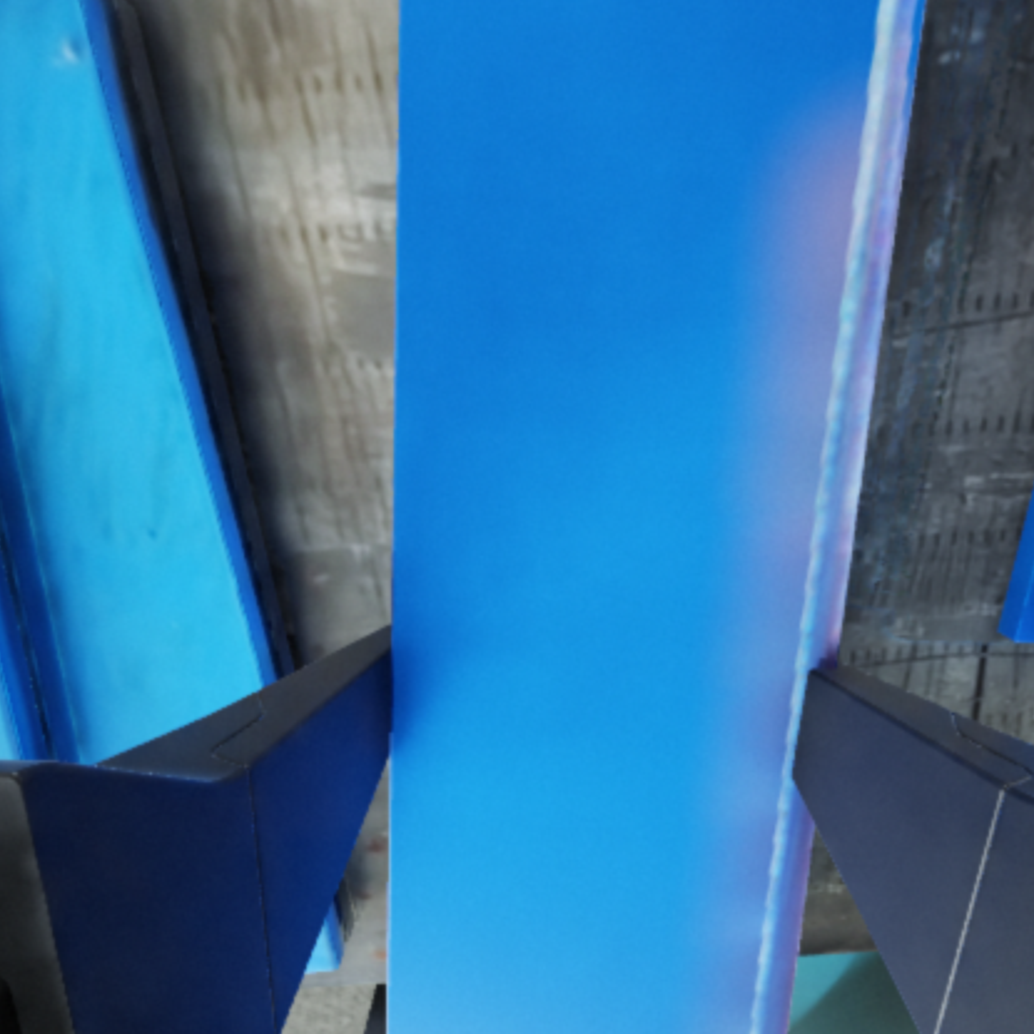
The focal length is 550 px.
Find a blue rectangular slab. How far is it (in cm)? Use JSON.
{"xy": [90, 302], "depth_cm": 13.5}
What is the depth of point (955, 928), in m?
0.062
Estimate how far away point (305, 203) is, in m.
0.146
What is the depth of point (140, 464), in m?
0.145
